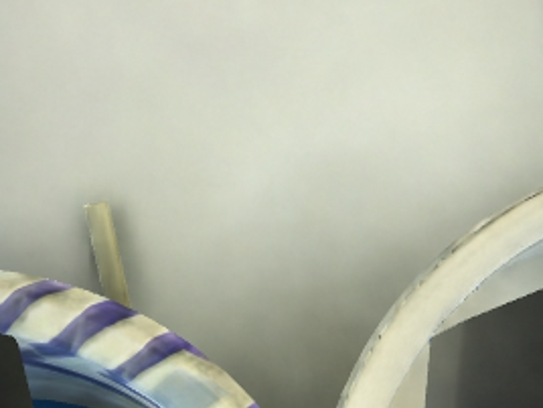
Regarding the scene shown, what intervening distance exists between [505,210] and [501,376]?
108 mm

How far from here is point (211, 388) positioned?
5.72 inches

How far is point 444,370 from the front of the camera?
0.07 metres

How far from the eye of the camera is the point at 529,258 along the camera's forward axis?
0.635ft

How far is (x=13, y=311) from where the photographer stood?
5.94 inches

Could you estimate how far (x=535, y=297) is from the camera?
41 mm

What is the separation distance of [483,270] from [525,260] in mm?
56

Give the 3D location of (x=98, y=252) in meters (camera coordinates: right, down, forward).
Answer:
(-0.042, 0.012, 0.192)

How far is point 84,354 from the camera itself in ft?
0.49

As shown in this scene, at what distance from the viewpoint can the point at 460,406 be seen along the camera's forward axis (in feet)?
0.19

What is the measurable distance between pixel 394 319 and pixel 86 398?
0.258 feet

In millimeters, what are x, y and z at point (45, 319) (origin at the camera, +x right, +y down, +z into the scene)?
(-42, 22, 150)

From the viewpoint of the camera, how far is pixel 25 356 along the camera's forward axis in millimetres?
166
